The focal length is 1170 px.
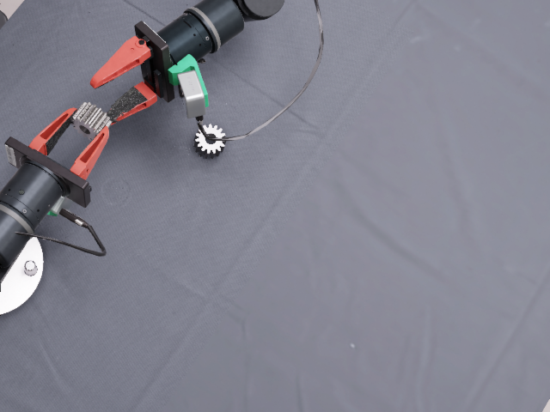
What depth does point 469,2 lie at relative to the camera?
1.71m

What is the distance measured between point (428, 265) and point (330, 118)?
0.798 feet

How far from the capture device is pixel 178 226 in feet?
5.09

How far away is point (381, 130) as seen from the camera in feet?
5.36

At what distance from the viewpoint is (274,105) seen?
5.304 ft

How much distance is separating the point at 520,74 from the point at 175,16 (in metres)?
0.50

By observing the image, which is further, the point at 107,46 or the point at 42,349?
the point at 107,46

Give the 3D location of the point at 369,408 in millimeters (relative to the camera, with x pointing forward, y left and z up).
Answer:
(1530, -123, -265)

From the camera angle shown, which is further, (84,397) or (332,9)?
(332,9)

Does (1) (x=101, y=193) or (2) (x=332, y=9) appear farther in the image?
(2) (x=332, y=9)

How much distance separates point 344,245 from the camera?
1.58 metres

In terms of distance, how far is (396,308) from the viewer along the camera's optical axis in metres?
1.57

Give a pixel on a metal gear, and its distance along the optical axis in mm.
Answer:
(88,124), 1354 mm

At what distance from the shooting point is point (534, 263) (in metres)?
1.62

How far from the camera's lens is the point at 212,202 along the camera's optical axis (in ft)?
5.14

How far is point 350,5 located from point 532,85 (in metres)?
0.29

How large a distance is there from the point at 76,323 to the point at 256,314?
0.763 ft

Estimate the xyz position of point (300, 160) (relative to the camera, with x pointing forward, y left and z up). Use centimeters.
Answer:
(160.2, -3.5, 6.3)
